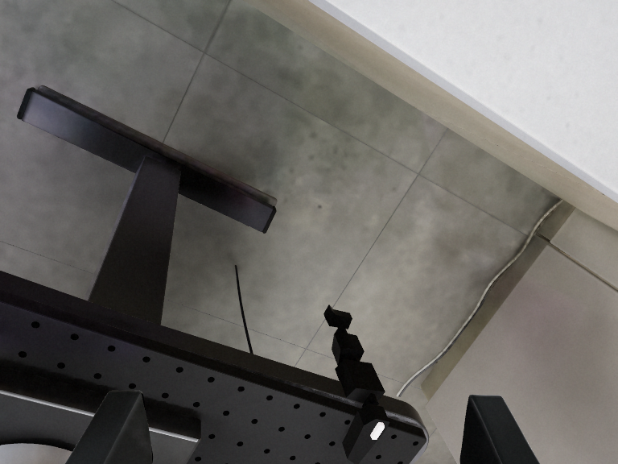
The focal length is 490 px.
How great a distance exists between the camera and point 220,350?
1.483ft

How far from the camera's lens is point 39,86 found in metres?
1.001

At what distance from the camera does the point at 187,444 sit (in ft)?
1.384

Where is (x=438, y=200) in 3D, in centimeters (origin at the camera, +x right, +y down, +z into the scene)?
(34.4, -8.4, 129.5)

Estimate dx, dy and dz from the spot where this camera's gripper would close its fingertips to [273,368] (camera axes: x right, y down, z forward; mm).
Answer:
(-34, 90, 349)

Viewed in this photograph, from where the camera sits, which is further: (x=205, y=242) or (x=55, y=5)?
(x=205, y=242)

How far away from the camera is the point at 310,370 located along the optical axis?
56.95 inches

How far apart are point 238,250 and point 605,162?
3.273ft

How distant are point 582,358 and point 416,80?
34.97 inches

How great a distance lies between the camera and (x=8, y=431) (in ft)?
1.249

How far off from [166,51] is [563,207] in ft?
3.598

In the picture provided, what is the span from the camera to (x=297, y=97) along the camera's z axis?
1.112m

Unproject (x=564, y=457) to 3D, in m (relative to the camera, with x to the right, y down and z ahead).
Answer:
(0.545, 0.480, 1.043)

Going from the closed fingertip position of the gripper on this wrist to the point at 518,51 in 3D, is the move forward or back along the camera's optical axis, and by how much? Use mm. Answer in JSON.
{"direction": "forward", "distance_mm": 158}

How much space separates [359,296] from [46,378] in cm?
104.0

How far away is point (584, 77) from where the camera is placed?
0.963 ft

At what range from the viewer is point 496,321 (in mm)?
1350

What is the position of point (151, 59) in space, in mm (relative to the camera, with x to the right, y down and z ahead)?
(-329, -361, 1021)

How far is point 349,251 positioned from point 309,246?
0.369 feet

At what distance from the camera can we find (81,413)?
387 mm

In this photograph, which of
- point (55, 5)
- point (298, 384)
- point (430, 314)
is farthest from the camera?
point (430, 314)

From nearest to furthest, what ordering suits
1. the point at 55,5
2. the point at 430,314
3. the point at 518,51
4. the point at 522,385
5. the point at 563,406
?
the point at 518,51 < the point at 55,5 < the point at 563,406 < the point at 522,385 < the point at 430,314

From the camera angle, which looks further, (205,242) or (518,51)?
(205,242)

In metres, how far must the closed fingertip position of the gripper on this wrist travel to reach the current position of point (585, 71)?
0.275

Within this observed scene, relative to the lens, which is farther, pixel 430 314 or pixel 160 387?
pixel 430 314

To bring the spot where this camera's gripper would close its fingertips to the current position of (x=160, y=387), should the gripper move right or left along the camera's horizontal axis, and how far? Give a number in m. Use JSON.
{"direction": "left", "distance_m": 0.128}
